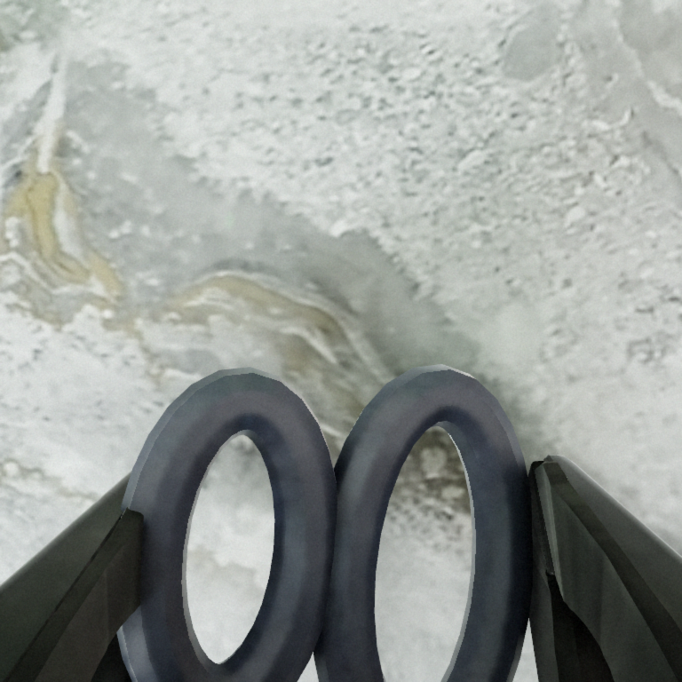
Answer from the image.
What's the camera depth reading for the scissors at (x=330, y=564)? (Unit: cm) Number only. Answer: 8.3
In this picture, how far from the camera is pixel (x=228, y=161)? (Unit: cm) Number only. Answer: 13.7
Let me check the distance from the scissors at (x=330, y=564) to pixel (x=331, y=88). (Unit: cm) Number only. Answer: 9.2
